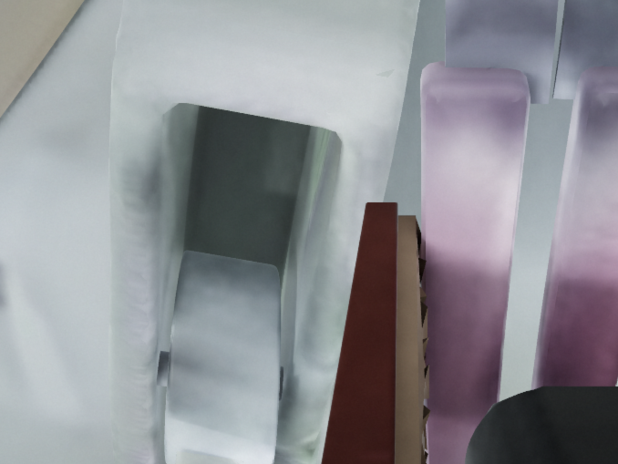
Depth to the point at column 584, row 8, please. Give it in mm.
90mm
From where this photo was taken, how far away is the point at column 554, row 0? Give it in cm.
8.9cm
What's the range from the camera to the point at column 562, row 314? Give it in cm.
10.6cm
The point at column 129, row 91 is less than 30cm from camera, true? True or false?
true
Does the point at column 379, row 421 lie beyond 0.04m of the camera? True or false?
true
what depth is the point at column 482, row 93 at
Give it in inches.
3.6in
